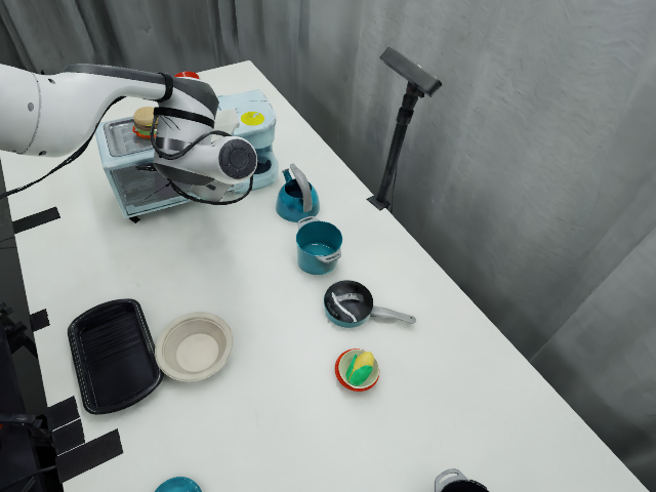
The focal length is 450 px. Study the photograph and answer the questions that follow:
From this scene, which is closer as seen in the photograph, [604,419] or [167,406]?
[167,406]

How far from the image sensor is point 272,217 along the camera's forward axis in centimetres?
121.1

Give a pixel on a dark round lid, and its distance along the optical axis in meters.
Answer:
(351,298), 0.999 meters

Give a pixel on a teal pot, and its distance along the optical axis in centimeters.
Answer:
[310,258], 104.4 centimeters

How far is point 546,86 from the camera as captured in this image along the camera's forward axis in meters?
0.905

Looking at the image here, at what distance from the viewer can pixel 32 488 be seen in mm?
759

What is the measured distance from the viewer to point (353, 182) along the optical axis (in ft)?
4.332

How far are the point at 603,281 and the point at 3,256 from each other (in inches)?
91.55

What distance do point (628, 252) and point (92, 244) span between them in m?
1.198

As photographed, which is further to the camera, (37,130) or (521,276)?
(521,276)

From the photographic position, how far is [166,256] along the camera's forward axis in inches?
43.50

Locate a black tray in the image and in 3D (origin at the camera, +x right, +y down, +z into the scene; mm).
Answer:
(105, 384), at (-450, 280, 886)

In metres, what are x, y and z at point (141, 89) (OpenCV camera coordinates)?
(-0.290, -0.244, 0.686)

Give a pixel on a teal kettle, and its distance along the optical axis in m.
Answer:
(302,205), 1.172 m

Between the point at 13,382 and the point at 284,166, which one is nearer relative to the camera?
the point at 13,382

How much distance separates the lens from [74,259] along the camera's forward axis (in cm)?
108.2

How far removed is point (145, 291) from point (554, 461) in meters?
0.923

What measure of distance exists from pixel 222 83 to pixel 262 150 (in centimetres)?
48.4

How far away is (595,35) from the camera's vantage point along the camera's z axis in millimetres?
787

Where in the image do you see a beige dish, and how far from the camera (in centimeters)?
[182, 339], 96.0 centimeters

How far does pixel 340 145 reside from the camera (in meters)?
1.835

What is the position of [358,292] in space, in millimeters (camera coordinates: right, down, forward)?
(68, 107, 1023)

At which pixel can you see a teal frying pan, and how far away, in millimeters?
(383, 313), 1008 millimeters
